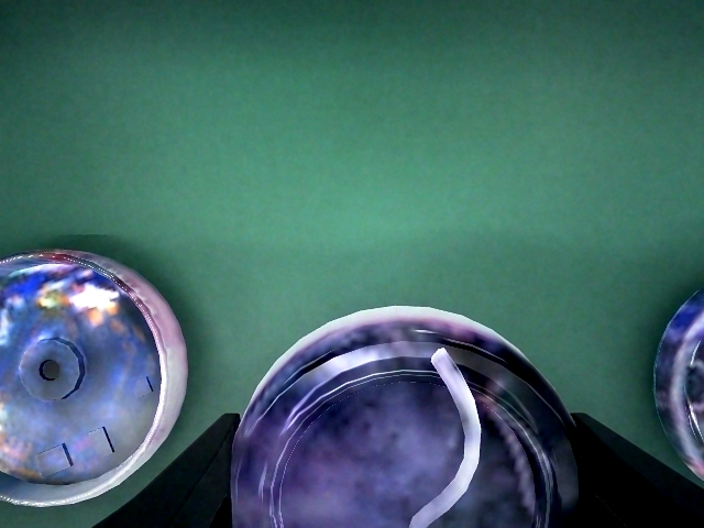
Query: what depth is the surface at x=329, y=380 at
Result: 9.9 centimeters
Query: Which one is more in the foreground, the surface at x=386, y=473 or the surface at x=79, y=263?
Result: the surface at x=386, y=473
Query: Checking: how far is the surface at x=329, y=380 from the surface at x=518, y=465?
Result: 3.6 centimeters
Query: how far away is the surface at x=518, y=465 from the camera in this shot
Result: 10.2 centimeters
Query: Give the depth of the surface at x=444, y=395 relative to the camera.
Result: 10.0 centimeters
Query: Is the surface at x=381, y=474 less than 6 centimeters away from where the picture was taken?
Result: no
